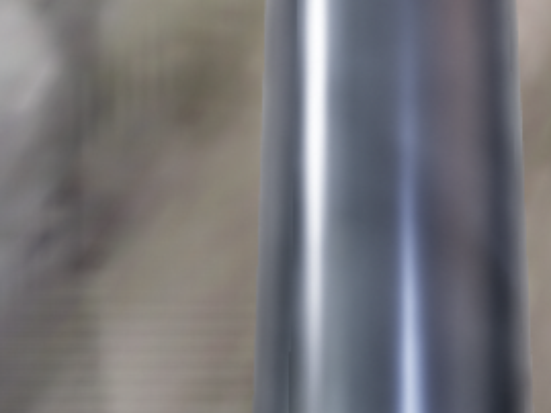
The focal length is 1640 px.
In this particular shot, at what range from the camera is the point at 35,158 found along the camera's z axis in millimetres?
183

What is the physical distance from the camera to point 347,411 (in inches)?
4.19

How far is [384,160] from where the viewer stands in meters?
0.114

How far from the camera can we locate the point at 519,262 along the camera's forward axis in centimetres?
11.6

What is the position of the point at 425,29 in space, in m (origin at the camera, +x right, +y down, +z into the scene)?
(0.011, -0.013, 0.118)

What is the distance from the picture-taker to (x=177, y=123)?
0.192 m

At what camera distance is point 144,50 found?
0.193m

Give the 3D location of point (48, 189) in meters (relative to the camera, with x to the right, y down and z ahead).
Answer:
(-0.025, -0.002, 0.182)

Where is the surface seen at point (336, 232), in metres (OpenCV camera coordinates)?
(0.004, 0.002, 0.112)

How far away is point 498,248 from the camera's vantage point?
0.114m

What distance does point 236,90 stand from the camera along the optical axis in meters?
0.196

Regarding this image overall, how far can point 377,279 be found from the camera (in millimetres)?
110
